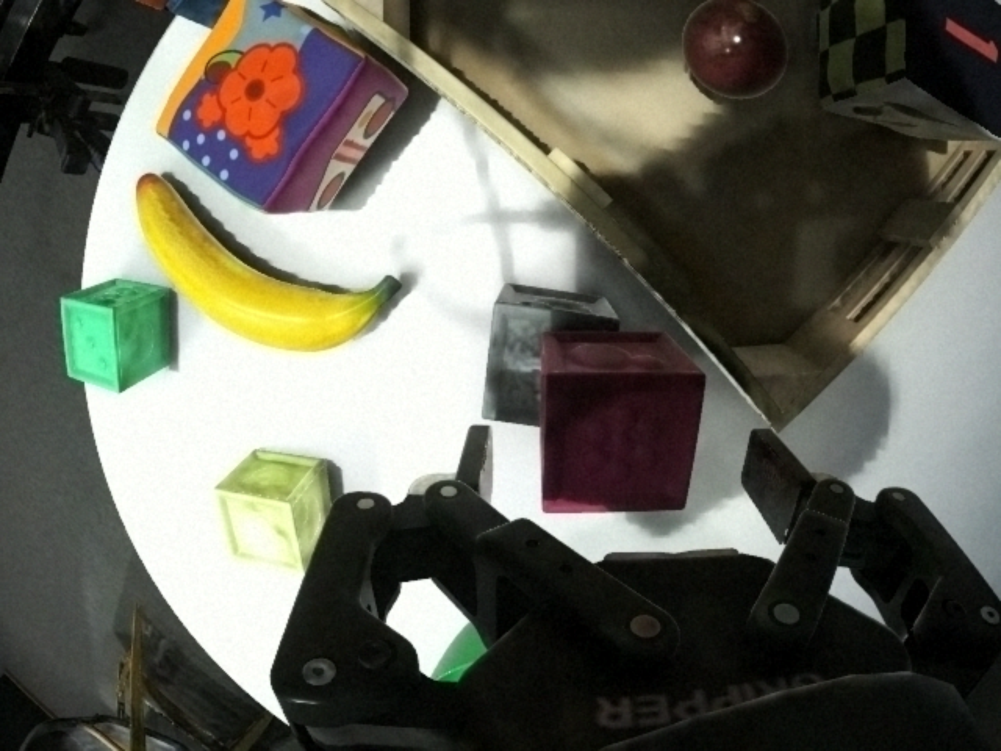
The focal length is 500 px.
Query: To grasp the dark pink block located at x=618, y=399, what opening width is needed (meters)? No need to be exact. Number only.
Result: 0.05
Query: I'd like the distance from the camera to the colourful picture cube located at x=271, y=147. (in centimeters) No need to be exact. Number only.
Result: 17
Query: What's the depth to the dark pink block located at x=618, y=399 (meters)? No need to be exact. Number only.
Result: 0.16
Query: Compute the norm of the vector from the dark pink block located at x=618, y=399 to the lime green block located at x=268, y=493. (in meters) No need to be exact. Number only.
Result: 0.21
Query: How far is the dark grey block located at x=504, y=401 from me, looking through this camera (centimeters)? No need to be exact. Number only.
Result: 23
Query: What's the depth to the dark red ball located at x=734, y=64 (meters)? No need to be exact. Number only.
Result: 0.17
